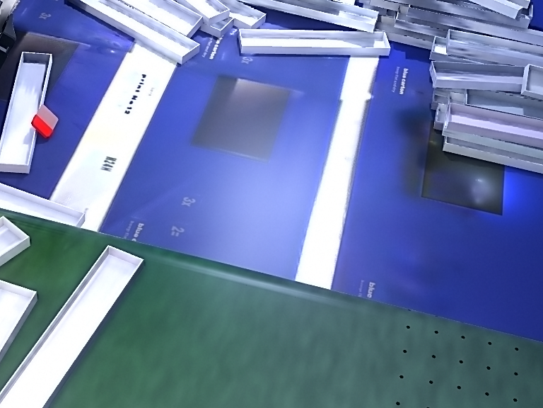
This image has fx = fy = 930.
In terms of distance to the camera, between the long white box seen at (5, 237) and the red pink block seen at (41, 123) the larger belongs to the red pink block.
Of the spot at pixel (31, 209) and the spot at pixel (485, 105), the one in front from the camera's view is the spot at pixel (31, 209).
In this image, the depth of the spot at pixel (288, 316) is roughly 4 ft.
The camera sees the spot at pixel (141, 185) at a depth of 5 ft.
